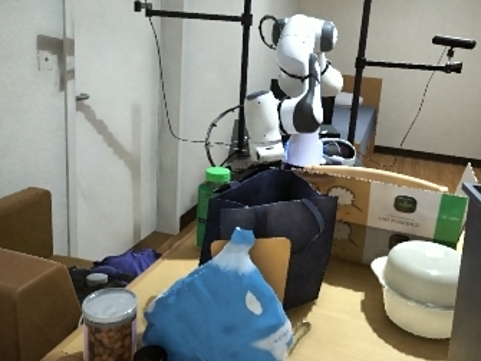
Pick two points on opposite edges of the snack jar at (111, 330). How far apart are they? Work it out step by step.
Real size ≈ 7.8 cm
Edge pixels: (83, 330), (136, 330)
Apparent size = 136 − 83 = 53 px
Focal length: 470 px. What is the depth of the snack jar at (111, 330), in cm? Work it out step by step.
Depth = focal length × real size / apparent size = 470 × 7.8 / 53 = 69.2 cm
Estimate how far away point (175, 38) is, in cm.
271.4
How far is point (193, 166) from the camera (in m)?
3.108
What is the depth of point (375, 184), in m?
1.063
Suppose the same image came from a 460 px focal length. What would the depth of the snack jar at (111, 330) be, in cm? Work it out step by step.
Depth = focal length × real size / apparent size = 460 × 7.8 / 53 = 67.7 cm
